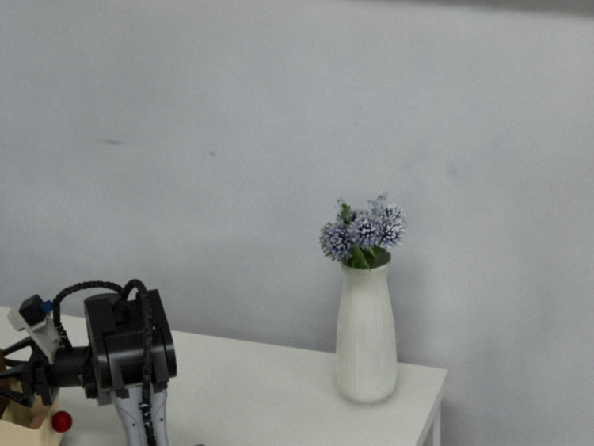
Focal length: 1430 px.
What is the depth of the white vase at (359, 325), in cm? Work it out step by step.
Real size ≈ 8.7 cm
Edges: (337, 325), (394, 325)
Size in the image = 394 − 337 = 57 px
Depth = focal length × real size / size in the image = 1430 × 8.7 / 57 = 218.3 cm
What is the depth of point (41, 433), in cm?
203.1
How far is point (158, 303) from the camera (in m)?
1.76
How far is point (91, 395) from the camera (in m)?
1.94
